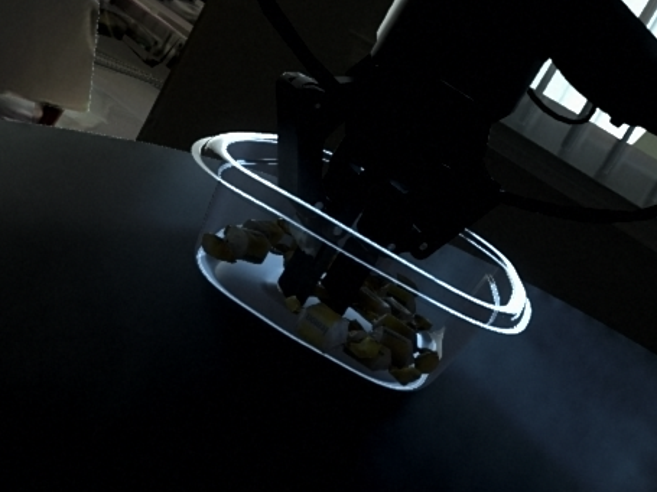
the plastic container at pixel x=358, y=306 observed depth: 0.29 m
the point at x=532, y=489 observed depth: 0.30 m
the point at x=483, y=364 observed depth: 0.41 m
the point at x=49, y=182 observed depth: 0.34 m
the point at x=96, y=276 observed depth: 0.28 m
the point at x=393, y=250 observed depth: 0.35 m
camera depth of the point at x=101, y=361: 0.23 m
